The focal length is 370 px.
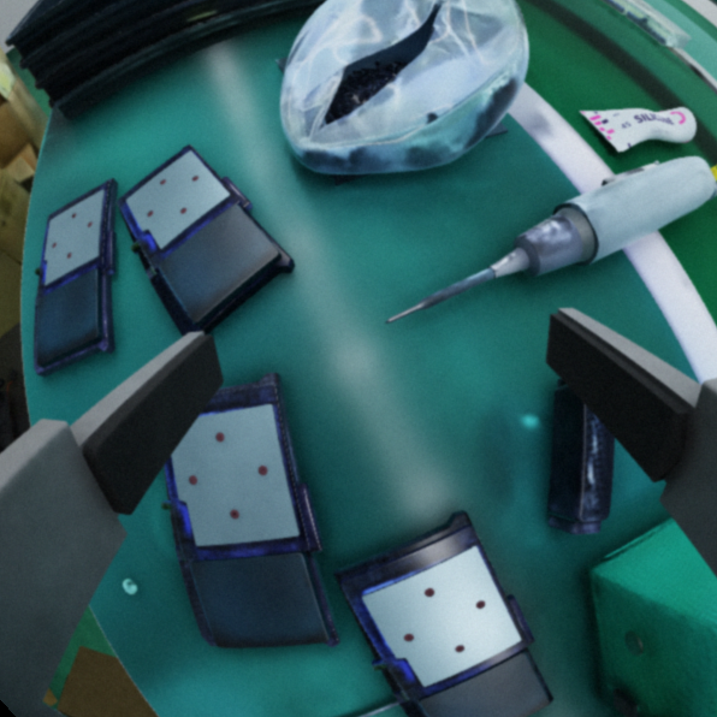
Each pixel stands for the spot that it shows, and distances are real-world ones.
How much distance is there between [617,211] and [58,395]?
32.2 centimetres

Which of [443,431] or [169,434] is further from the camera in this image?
[443,431]

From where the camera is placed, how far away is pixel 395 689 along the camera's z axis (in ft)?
0.393

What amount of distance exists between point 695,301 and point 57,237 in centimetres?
41.9

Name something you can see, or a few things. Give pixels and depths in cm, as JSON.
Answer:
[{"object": "housing", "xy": [225, 463], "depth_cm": 14.5}, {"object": "electric screwdriver", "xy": [567, 233], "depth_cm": 14.8}]

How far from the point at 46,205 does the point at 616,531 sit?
0.434 meters

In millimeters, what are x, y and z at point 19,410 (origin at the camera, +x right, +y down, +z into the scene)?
(-725, 126, 561)

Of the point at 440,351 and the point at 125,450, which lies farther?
the point at 440,351

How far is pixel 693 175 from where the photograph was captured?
0.490ft

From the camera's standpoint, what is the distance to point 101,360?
0.172m

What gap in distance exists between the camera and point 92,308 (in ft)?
0.542

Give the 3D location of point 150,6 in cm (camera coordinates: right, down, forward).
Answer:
(-18.5, -28.1, 17.4)

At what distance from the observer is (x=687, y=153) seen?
21.1 centimetres

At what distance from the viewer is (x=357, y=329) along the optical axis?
6.74 inches

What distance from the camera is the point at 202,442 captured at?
0.147 m

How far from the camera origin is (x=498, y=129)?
7.83 inches

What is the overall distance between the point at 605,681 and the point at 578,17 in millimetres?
663
